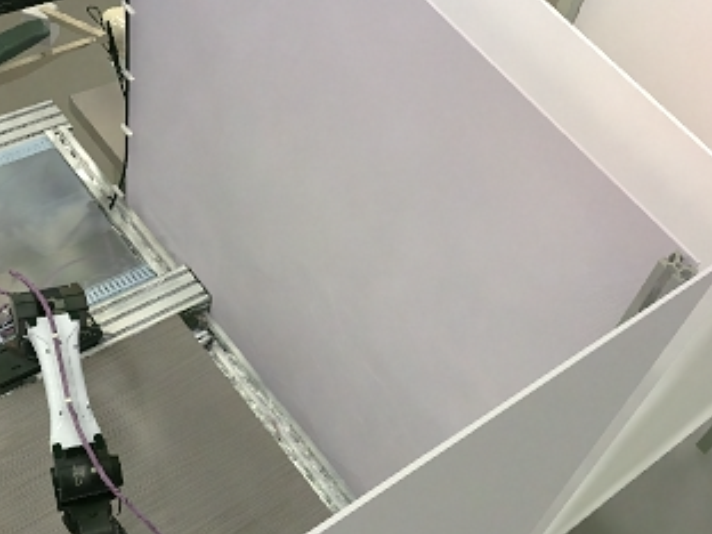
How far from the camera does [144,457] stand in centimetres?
177.0

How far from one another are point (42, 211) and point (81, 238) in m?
0.098

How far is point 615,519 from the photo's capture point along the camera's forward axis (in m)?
2.701

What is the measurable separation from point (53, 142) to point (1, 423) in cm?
65.0

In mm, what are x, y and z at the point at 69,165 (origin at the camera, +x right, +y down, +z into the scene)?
(-571, -204, 2142)

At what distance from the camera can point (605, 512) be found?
106.69 inches

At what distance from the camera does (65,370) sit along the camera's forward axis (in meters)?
1.399

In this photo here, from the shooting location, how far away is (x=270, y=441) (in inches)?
71.91

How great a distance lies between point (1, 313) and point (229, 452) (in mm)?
483

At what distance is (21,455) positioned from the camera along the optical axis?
1739 millimetres

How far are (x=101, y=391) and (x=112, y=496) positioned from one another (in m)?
0.460

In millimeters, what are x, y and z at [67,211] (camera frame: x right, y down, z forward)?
(-555, -108, 2065)

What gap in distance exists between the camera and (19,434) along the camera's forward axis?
69.32 inches

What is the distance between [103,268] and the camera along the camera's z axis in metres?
1.996

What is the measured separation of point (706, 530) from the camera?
2725 millimetres

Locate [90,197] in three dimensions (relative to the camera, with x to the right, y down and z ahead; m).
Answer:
(-0.520, -0.137, 2.096)
